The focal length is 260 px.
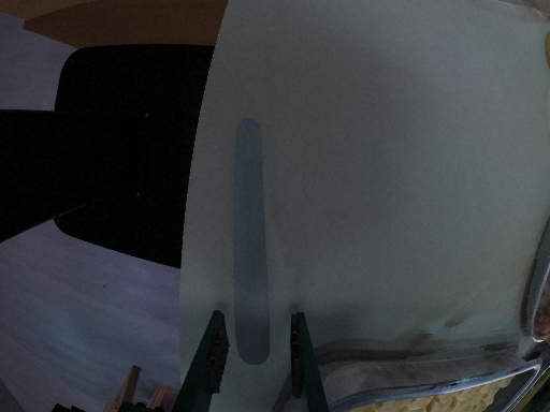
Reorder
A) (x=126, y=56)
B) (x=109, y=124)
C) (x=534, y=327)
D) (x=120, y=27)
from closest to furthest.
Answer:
(x=534, y=327), (x=109, y=124), (x=120, y=27), (x=126, y=56)

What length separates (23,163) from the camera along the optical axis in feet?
0.579

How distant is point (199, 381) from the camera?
0.089 m

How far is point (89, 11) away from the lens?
26.3 centimetres

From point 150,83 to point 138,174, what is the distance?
0.610 feet

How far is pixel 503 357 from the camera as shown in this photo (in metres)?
0.160

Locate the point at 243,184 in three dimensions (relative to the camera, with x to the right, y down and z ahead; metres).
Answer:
(-0.017, -0.011, 0.133)

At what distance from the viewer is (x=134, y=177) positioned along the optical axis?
45.8 centimetres

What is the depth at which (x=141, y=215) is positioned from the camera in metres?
0.495

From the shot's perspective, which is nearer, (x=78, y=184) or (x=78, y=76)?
(x=78, y=184)

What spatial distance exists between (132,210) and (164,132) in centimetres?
18.2

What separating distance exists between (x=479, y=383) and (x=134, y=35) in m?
0.738

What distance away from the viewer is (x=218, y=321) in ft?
0.432

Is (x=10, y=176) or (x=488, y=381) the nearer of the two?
(x=488, y=381)

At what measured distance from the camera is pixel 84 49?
40.0cm

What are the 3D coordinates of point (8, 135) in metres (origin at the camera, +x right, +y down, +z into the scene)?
(-0.261, -0.069, 0.146)

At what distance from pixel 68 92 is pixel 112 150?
286 millimetres

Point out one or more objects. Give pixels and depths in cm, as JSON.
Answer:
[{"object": "rectangular tray", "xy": [436, 378], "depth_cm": 14.0}, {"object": "grey filling spatula", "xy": [252, 249], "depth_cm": 14.2}]
